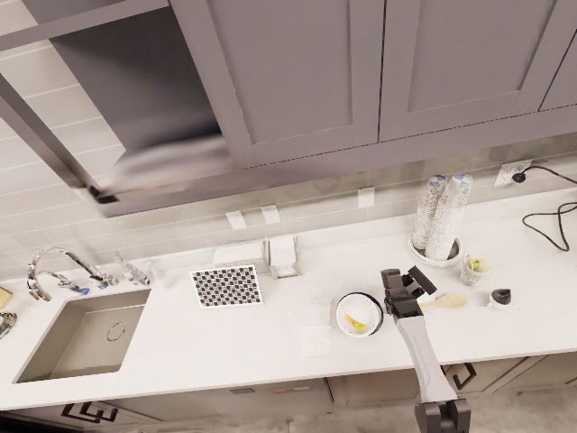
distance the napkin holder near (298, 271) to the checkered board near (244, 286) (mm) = 260
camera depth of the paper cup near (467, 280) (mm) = 1017
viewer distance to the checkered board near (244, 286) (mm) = 1140
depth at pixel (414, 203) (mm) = 1193
